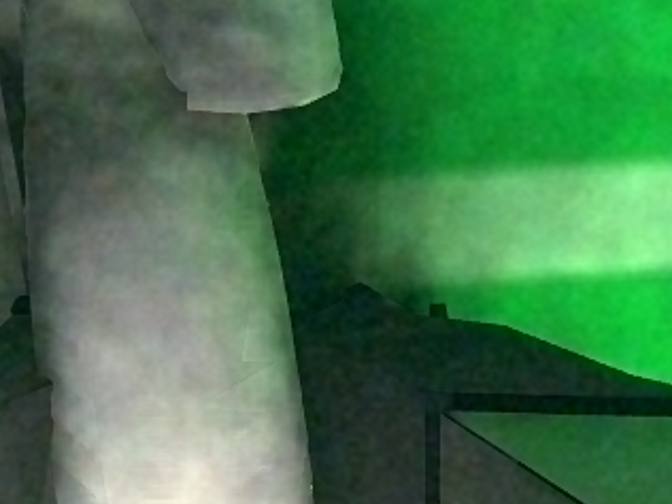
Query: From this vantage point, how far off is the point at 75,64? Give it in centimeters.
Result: 8.7 centimeters
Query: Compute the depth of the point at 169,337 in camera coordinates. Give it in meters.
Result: 0.083 meters
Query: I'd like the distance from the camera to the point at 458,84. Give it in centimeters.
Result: 10.2 centimeters
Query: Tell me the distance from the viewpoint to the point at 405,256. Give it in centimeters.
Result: 10.6 centimeters
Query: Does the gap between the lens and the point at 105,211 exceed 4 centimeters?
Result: Yes
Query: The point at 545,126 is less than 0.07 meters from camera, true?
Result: No
